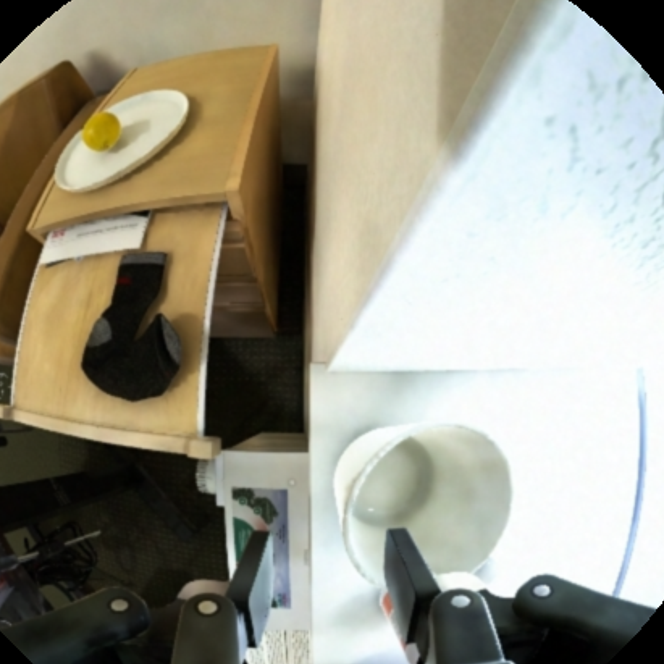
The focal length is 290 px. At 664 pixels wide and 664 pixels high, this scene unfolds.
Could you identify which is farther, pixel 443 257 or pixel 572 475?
pixel 572 475

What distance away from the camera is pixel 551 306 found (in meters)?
0.09

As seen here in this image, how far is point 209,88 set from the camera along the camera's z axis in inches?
15.18

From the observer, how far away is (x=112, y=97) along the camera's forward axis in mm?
379

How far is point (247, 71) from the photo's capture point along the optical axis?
16.09 inches

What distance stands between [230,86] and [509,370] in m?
0.62

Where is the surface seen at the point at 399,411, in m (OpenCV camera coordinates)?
(0.054, 0.062, 0.224)

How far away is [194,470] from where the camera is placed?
0.84m

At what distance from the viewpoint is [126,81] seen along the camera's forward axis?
0.40 m

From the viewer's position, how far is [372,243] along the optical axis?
87mm

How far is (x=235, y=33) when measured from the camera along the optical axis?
50.8 centimetres

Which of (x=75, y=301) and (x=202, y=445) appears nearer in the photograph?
(x=202, y=445)

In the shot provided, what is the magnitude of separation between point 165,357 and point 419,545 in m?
0.28

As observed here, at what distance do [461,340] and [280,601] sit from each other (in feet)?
1.42

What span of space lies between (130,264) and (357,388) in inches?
12.26

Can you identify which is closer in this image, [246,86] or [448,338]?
[448,338]

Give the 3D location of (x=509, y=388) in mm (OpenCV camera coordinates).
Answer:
(169, 51, 241)
